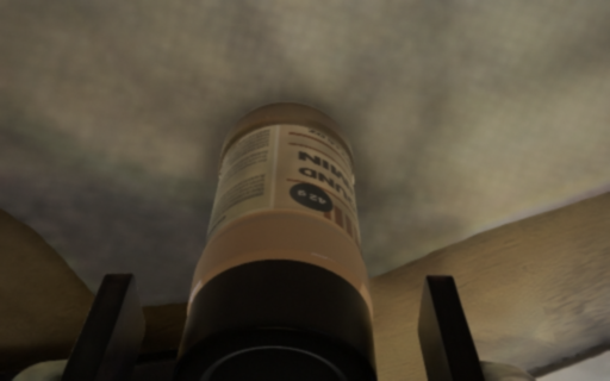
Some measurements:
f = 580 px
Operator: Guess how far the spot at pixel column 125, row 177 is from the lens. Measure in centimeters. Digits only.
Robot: 20.5
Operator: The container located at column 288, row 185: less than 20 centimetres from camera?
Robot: Yes.
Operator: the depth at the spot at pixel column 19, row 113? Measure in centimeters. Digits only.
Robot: 18.7
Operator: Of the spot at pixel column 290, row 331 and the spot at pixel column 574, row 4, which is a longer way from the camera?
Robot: spot at pixel column 574, row 4
